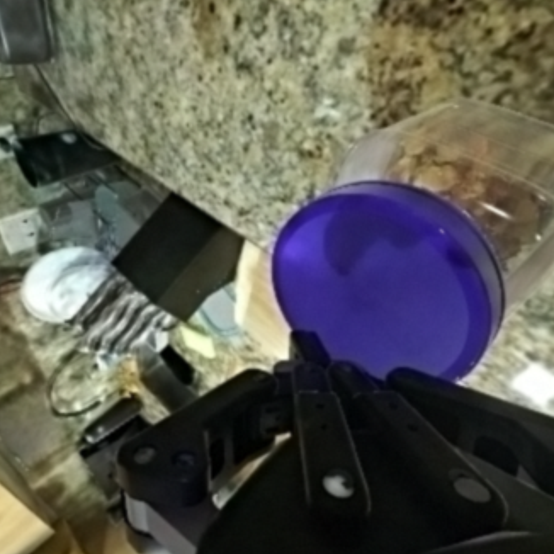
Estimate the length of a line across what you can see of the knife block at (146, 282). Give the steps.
Real size ≈ 16.7 cm
Edge pixels: (115, 255), (190, 319)
Size in pixels = √((190 − 115)² + (319 − 255)²) = 99 px
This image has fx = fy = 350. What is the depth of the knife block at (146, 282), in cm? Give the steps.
Distance from the camera = focal length × real size / size in pixels = 350 × 16.7 / 99 = 59.0 cm
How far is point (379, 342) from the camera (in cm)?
17.8
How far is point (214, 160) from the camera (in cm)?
44.8
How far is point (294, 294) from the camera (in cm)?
20.6
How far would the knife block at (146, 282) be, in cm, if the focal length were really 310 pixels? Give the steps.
Distance from the camera = focal length × real size / size in pixels = 310 × 16.7 / 99 = 52.3 cm
